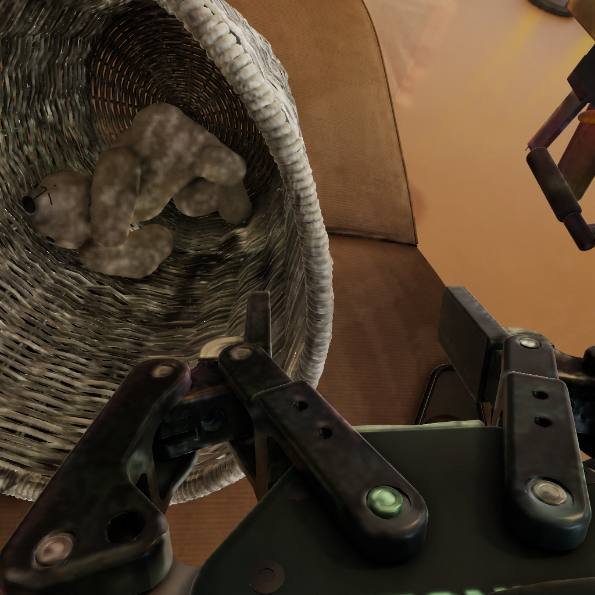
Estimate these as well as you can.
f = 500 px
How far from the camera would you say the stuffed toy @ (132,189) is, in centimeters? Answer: 34 centimeters
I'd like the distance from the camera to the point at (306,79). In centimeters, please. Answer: 58 centimeters
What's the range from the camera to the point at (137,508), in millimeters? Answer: 79 millimeters
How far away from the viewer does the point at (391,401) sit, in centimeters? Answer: 39 centimeters
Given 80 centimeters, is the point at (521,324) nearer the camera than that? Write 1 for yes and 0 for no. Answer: 0
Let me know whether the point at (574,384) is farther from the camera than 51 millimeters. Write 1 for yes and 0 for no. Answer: 1
